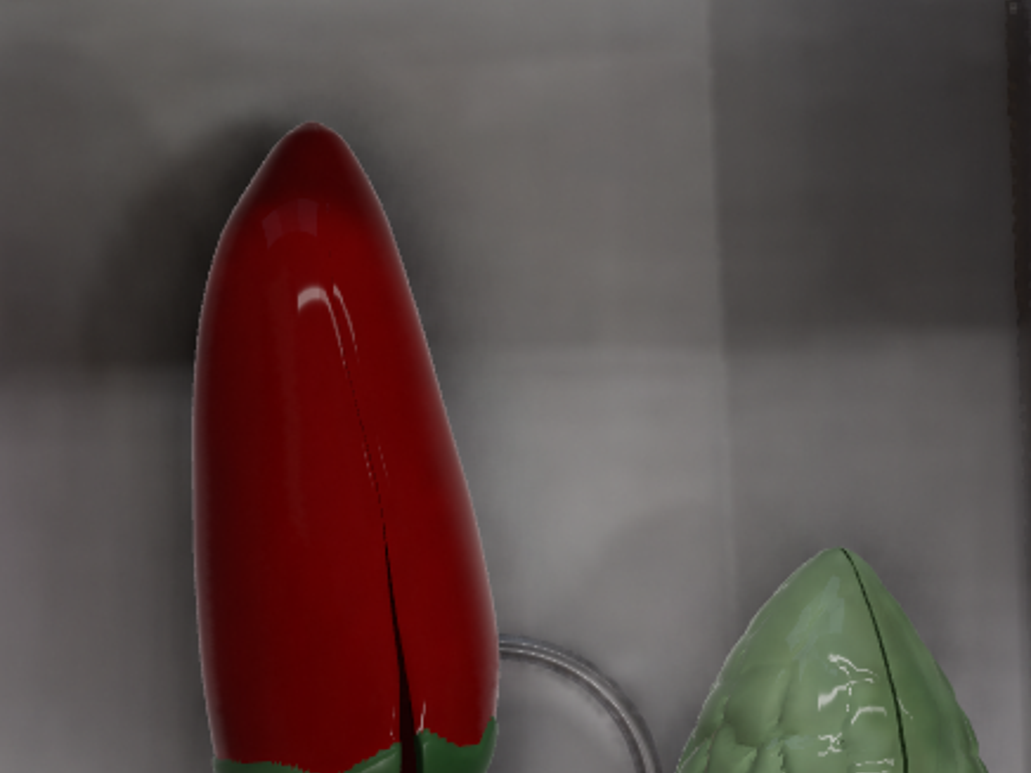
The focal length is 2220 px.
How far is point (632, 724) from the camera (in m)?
0.267
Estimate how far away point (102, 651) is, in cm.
26.4
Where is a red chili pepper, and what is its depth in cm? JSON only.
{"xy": [334, 469], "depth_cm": 23.3}
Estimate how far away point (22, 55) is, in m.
0.257
